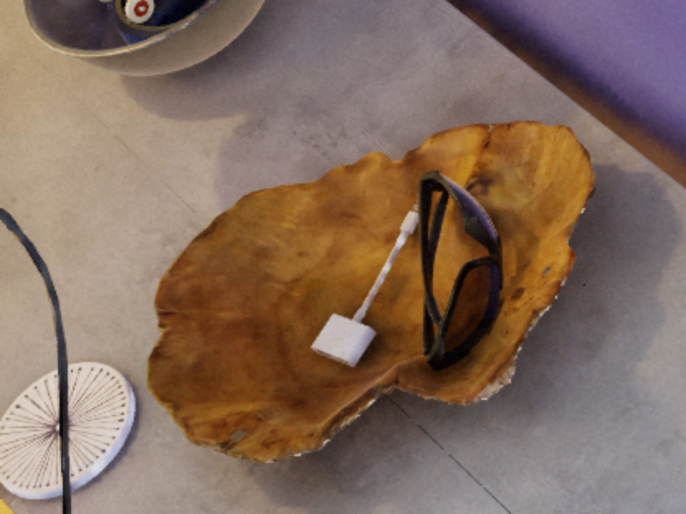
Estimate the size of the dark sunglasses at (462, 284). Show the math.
Physical size ≈ 10.9 cm
Edges: (458, 185), (465, 356)
Size in the image = √((465 - 458)² + (356 - 185)²) = 171 px
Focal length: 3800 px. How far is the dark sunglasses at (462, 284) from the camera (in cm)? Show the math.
Distance = focal length · physical size / size in the image = 3800 · 10.9 / 171 = 242.2 cm
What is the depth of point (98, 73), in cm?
269.2
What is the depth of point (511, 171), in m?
2.384
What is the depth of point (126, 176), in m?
2.608
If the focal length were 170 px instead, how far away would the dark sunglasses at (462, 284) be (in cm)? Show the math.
Distance = focal length · physical size / size in the image = 170 · 10.9 / 171 = 10.8 cm
